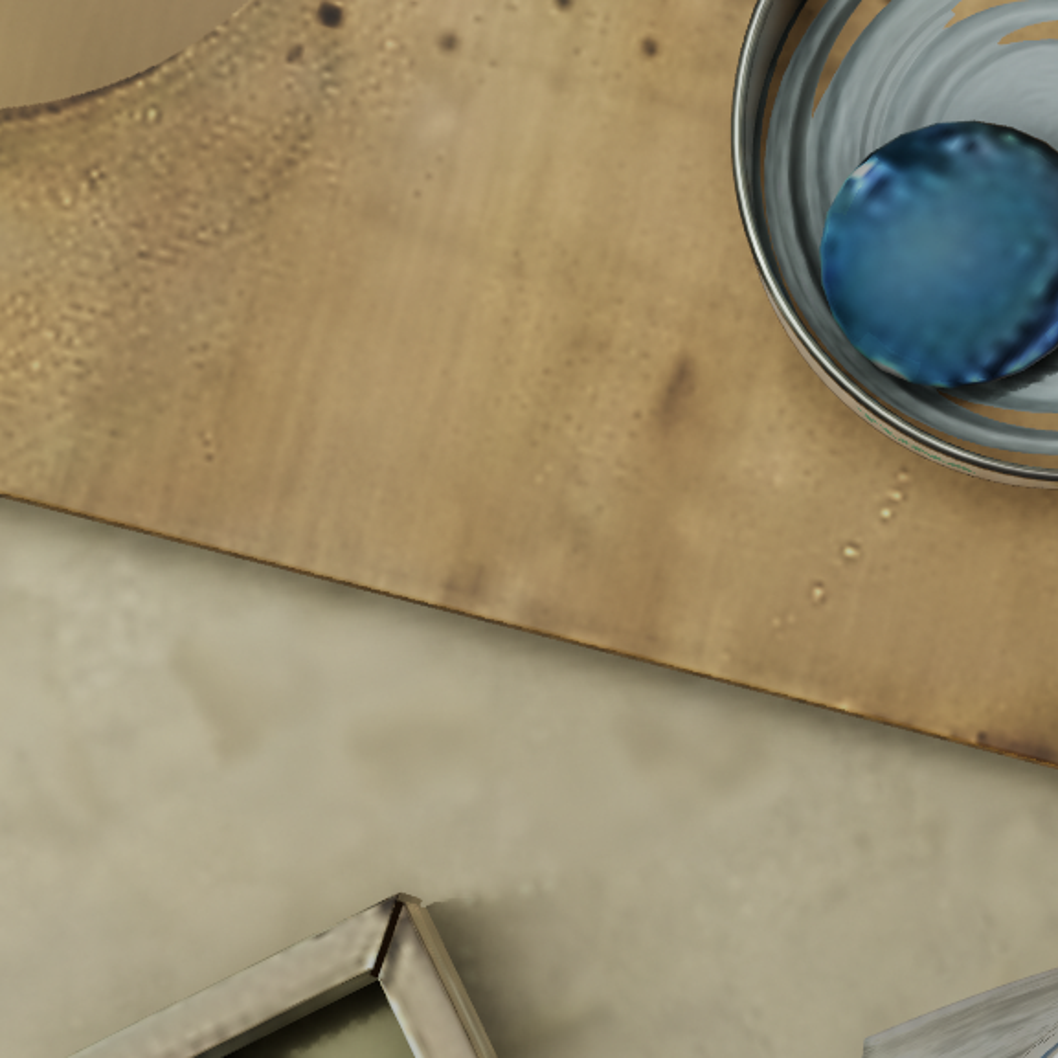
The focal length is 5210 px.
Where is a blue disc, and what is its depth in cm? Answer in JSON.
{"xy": [921, 280], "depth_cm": 66.0}
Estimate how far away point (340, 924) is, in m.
0.65
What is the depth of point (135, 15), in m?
0.68
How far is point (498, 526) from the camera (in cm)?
67.5
